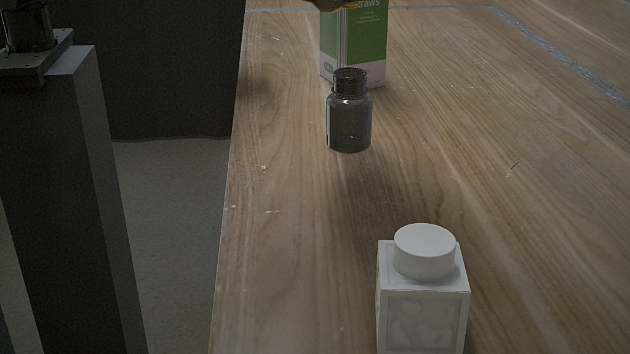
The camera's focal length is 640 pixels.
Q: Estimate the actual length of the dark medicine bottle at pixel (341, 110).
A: 3.5in.
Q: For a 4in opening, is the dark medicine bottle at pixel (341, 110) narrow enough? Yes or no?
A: Yes.
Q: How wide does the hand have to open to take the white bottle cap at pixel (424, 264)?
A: 1.4in.
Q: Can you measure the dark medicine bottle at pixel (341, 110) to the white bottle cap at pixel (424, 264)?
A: 11.0in.
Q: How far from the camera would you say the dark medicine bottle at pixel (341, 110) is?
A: 24.4in.
